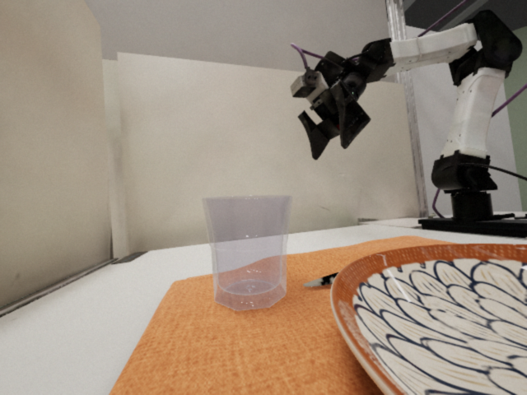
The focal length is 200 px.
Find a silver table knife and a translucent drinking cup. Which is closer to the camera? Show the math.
Silver table knife: pixel (326, 281), depth ≈ 19.2 cm
Translucent drinking cup: pixel (258, 253), depth ≈ 15.5 cm
Compare the depths: 15.5 < 19.2
Answer: translucent drinking cup
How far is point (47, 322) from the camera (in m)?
0.18
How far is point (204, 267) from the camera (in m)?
0.31
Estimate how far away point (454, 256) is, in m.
0.16
